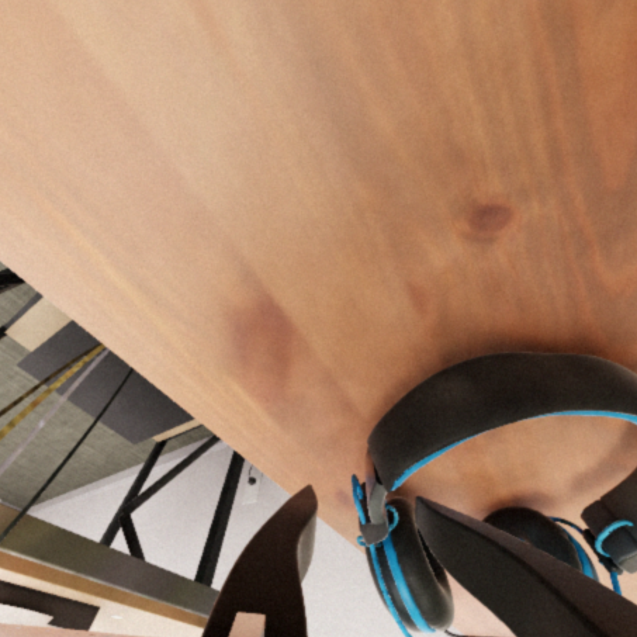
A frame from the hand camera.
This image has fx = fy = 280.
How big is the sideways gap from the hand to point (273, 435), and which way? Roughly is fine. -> 5cm left
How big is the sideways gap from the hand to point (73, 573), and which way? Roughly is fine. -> 31cm left
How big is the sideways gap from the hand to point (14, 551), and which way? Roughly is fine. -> 34cm left
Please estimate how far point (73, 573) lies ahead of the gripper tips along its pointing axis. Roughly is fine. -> About 20cm
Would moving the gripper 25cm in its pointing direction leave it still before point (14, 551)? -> Nope
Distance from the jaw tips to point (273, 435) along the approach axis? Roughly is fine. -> About 2cm
